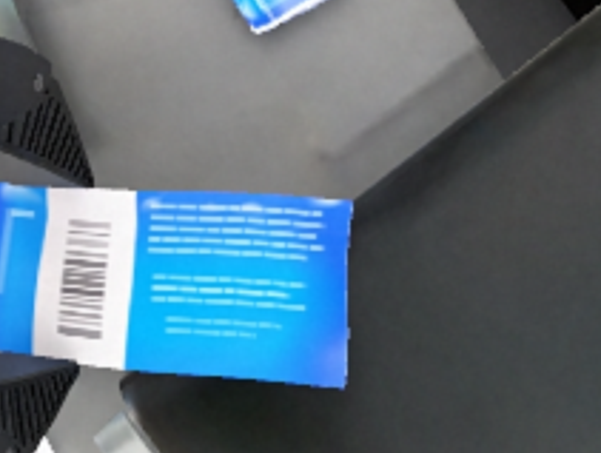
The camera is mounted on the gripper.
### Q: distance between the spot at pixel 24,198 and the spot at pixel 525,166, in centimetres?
19.1

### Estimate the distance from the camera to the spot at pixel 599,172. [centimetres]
24.9

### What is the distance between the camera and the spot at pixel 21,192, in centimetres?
19.6

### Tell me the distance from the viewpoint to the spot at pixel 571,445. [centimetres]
23.7

